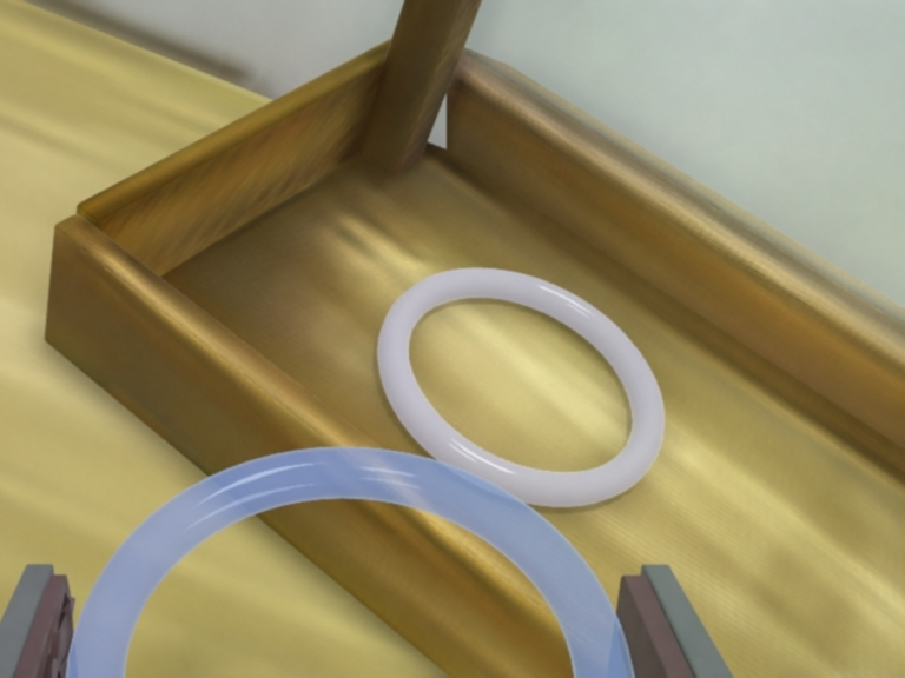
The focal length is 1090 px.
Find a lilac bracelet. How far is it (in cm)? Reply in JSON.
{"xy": [524, 479], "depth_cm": 23.9}
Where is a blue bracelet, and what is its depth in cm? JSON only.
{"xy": [556, 566], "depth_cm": 14.8}
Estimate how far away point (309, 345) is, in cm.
26.3
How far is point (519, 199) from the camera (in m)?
0.323
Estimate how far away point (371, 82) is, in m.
0.299
